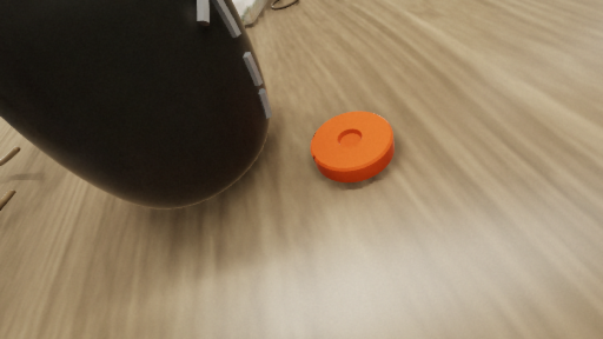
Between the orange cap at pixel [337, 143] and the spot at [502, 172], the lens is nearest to the spot at [502, 172].
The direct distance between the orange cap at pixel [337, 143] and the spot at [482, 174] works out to 56 millimeters.
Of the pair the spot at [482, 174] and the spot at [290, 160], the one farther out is the spot at [290, 160].
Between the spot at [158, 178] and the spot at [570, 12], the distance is 209 millimeters.
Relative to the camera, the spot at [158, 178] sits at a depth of 112 millimeters.
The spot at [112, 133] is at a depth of 95 millimeters.
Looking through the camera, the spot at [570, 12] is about 153 millimeters away.
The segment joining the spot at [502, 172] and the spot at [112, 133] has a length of 132 millimeters.
